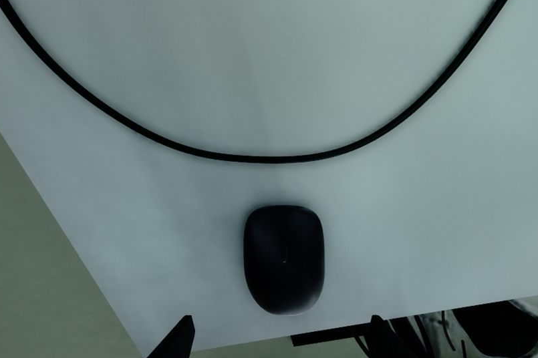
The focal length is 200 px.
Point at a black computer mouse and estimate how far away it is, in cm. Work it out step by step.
Pixel: (276, 286)
Edges: (244, 260), (324, 260)
Size in the image = 324 - 244 = 80 px
True size ≈ 6.6 cm
Distance = focal length * true size / size in the image = 200 * 6.6 / 80 = 16.5 cm
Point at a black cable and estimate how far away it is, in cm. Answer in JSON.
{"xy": [117, 116], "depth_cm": 14.5}
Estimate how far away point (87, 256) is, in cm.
18.8
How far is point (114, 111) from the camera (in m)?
0.14
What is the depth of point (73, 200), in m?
0.17
